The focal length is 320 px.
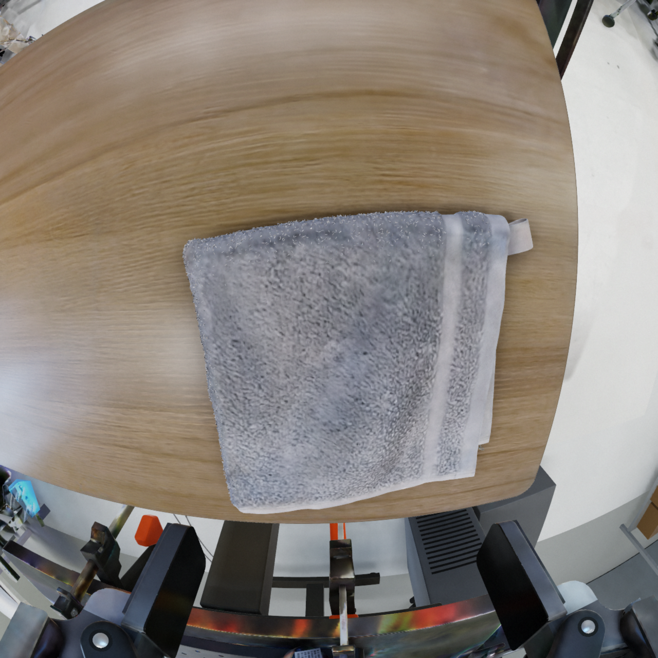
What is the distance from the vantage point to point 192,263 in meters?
0.144

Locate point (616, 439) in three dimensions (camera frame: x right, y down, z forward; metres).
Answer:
(1.438, 0.554, 1.077)

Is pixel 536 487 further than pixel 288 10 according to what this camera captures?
Yes

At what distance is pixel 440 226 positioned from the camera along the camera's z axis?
0.472 feet

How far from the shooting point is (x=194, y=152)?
0.515ft

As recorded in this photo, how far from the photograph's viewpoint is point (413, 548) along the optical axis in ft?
3.006

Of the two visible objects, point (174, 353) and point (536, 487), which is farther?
point (536, 487)

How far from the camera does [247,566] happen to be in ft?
1.054

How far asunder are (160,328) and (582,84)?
4.877 feet

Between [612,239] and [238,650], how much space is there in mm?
1461

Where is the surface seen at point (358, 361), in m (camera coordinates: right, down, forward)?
(0.015, 0.016, 0.163)

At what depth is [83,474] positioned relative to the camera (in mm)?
220

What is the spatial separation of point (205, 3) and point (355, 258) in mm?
213

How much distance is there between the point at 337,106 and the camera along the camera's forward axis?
15.1 cm

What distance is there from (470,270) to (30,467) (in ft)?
1.491

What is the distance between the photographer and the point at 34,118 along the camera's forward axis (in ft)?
0.453

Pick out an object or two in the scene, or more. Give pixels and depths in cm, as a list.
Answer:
- gray towel (376,358): 16.0 cm
